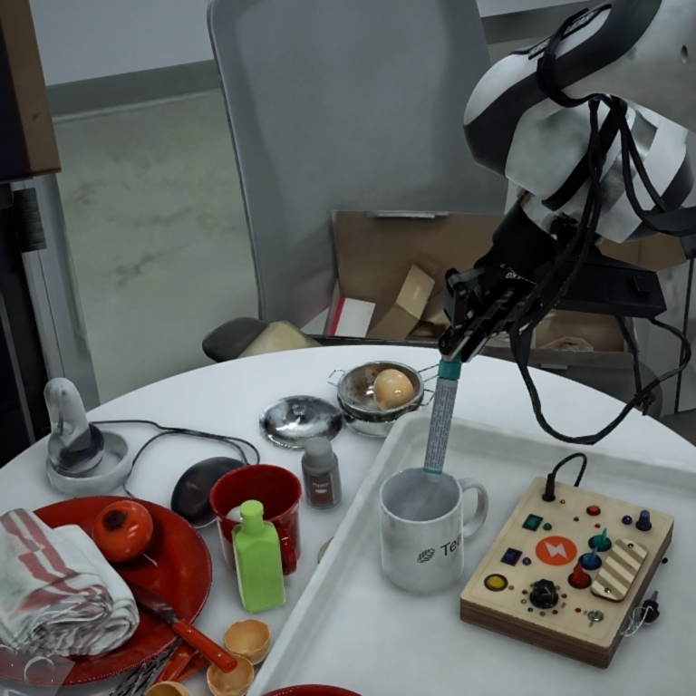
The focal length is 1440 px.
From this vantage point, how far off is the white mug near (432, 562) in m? ~1.4 m
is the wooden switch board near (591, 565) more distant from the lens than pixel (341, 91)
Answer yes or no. no
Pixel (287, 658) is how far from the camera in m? ~1.3 m
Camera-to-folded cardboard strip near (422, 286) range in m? ~2.0 m
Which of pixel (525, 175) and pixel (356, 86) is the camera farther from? pixel (356, 86)
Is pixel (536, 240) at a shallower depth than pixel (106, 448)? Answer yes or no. yes
